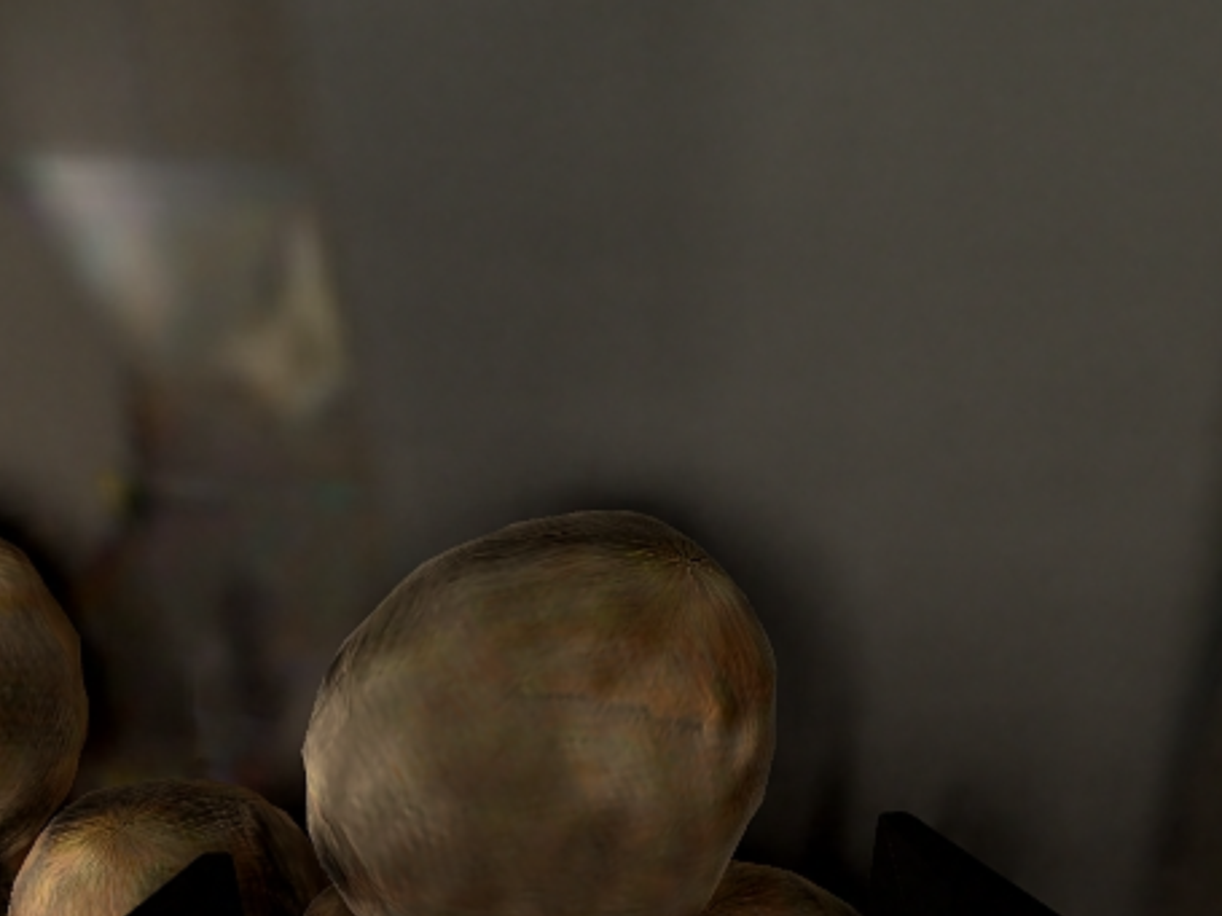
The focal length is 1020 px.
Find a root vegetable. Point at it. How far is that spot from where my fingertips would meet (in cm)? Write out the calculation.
Where the fingertips would meet: at (553, 876), depth ≈ 10.9 cm
Root vegetable: at (535, 686), depth ≈ 9.0 cm
Forward = object depth - fingertip depth = 9.0 - 10.9 = -1.9 cm
Right of the fingertips ≈ -0.2 cm
Down from the fingertips ≈ -2.4 cm
Straight-line distance = sqrt(forward^2 + right^2 + down^2) = sqrt((-1.9)^2 + (-0.2)^2 + (-2.4)^2) = 3.1 cm
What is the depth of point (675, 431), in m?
0.111
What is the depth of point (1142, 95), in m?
0.089
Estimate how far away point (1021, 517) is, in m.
0.107
